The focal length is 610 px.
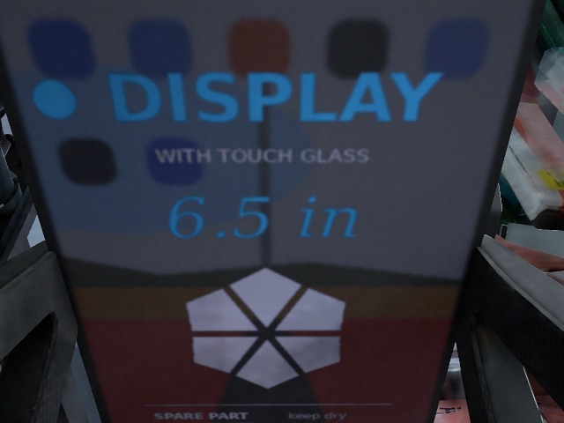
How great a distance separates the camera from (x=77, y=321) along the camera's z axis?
0.376 ft

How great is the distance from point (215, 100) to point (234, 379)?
0.06 meters

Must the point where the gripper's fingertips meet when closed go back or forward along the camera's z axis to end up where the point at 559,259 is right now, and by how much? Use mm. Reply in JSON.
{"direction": "forward", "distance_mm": 263}

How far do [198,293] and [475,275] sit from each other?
0.05 metres

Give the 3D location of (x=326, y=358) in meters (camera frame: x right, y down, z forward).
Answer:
(0.009, 0.029, 0.122)

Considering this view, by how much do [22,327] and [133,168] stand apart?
0.03 metres

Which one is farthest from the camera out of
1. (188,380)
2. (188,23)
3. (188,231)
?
(188,380)

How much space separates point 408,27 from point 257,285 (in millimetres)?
52

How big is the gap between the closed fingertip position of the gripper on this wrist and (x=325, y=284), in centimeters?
1.3

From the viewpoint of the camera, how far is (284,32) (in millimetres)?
81

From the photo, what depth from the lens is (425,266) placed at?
0.11 meters

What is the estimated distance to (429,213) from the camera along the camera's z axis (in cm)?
9.9

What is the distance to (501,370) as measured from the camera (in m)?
0.10

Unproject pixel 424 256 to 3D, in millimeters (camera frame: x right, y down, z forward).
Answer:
(25, 8, 105)

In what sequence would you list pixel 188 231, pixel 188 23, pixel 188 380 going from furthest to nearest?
1. pixel 188 380
2. pixel 188 231
3. pixel 188 23

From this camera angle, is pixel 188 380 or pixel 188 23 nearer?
pixel 188 23

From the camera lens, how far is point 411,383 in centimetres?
12.7

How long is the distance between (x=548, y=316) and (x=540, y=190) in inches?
15.63

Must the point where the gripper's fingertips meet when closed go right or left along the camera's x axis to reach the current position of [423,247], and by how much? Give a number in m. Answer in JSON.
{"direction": "right", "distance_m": 0.027}

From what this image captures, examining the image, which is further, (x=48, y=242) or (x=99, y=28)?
(x=48, y=242)

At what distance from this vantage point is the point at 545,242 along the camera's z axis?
1.502ft

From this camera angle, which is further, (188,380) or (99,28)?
(188,380)

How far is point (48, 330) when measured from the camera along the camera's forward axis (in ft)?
0.34

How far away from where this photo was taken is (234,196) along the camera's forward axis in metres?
0.10

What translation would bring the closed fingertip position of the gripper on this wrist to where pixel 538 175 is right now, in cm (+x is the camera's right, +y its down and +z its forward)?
(19.7, -3.6, 34.1)

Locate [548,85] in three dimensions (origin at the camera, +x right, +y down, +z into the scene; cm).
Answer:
(22.7, -10.8, 51.6)
